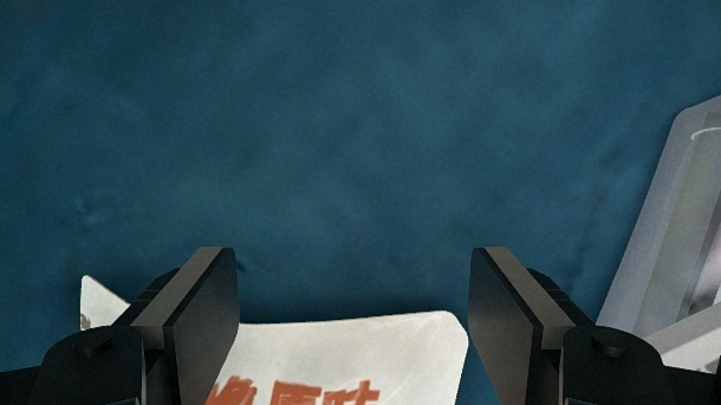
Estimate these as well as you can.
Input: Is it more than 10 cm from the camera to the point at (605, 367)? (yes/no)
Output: no
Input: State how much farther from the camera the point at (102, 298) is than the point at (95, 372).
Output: Approximately 8.0 cm.
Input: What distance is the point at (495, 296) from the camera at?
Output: The camera is 9.3 cm from the point at (495, 296).
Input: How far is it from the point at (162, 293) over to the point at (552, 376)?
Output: That's roughly 6.5 cm.
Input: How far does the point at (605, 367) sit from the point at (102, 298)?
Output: Close to 13.3 cm.
